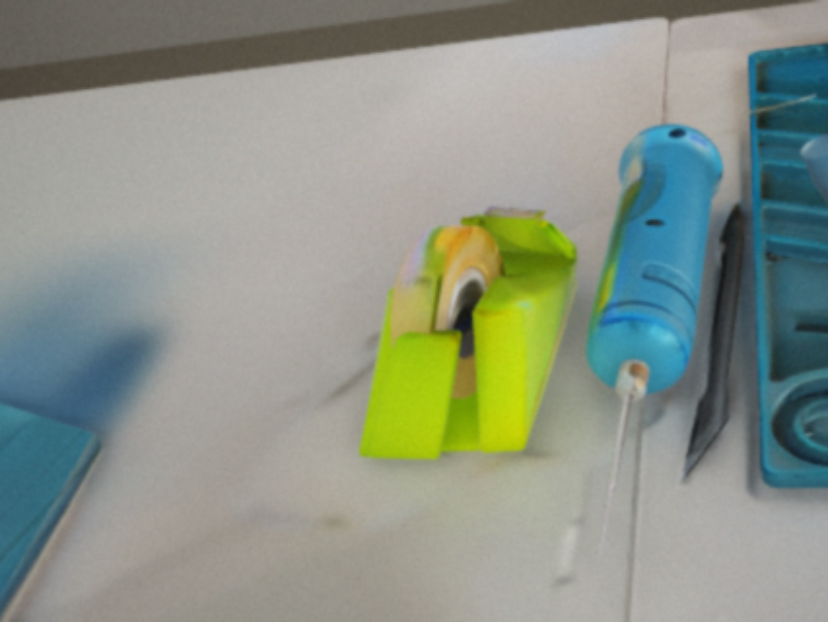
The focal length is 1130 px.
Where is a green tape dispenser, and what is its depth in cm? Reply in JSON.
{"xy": [494, 317], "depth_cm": 34.9}
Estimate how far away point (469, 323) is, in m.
0.386
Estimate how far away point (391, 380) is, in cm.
36.7
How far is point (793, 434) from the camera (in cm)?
34.4
